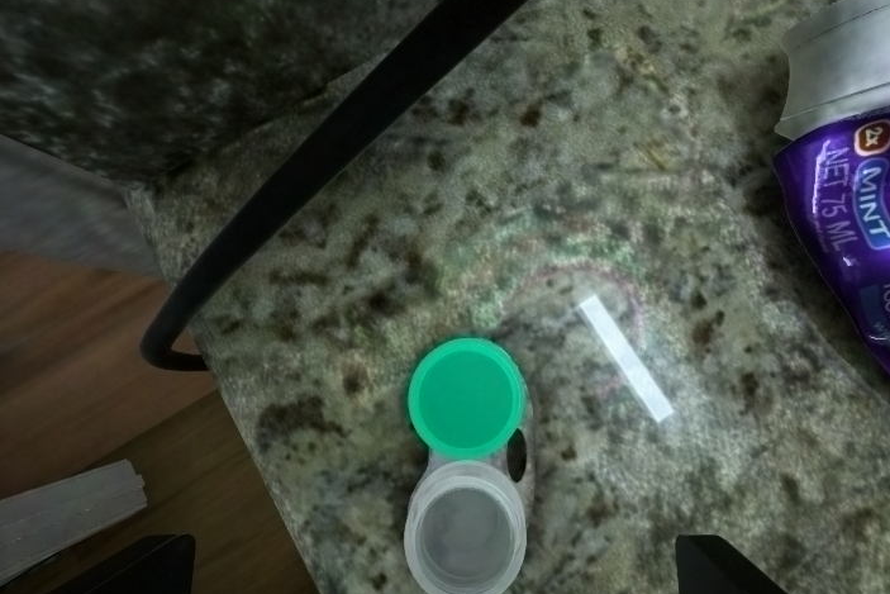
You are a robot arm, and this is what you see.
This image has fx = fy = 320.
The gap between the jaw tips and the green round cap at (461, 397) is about 32mm.
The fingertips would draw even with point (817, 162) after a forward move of 18mm.
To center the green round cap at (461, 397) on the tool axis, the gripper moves 2mm right and 27mm up.
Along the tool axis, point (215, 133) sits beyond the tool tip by 32mm.
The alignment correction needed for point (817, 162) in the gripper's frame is 103mm right and 92mm up.
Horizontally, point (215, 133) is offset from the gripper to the left.
